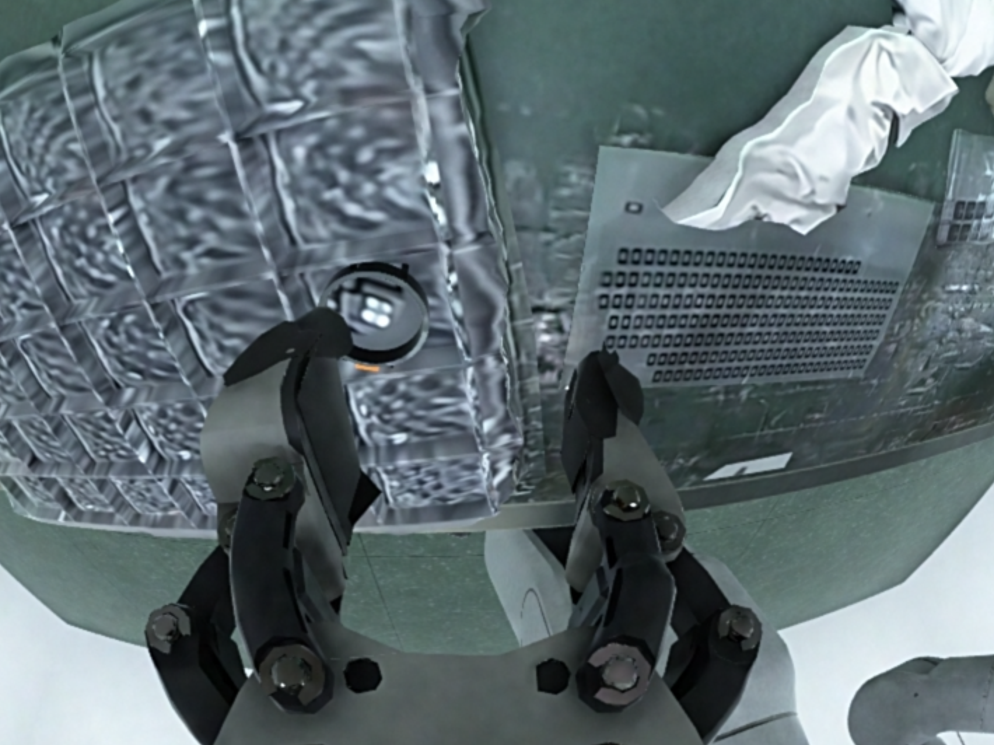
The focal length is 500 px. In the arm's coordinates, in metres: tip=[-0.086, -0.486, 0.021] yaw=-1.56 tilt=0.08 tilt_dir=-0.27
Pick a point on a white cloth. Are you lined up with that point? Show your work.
White cloth: pixel (815, 129)
Spot straight below the gripper: (458, 255)
Error right in the picture ≈ 0.159 m
Error up in the picture ≈ 0.061 m
Picture right, in the arm's axes = (cos(yaw), sin(yaw)) = (cos(-1.56), sin(-1.56)) = (0.011, -1.000)
Picture up, in the arm's axes = (-sin(yaw), cos(yaw)) = (1.000, 0.011)
Move = error right * picture right + error up * picture up = 0.159 * (0.011, -1.000) + 0.061 * (1.000, 0.011) = (0.063, -0.158) m
New position = tip + move = (-0.086, -0.486) + (0.063, -0.158) = (-0.023, -0.644) m
Length of the move = sqrt(0.063^2 + (-0.158)^2) = 0.170 m
Lined up (within 0.02 m)? 0.170 >= 0.02, so no
